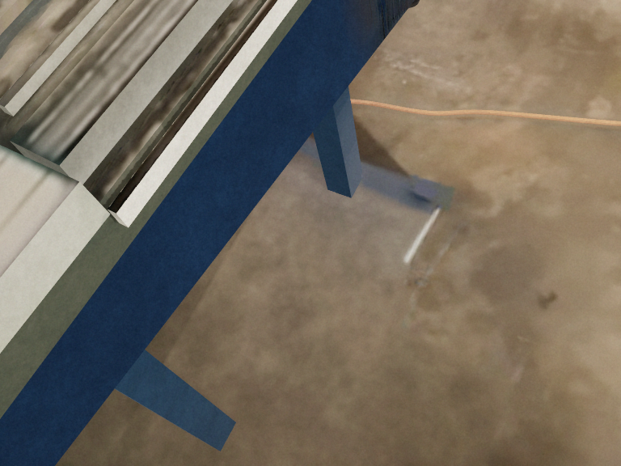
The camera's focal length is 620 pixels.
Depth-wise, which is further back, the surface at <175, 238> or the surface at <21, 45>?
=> The surface at <175, 238>
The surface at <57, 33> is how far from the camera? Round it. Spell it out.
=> Thirty-six centimetres
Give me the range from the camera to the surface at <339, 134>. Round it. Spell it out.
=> Ninety-nine centimetres
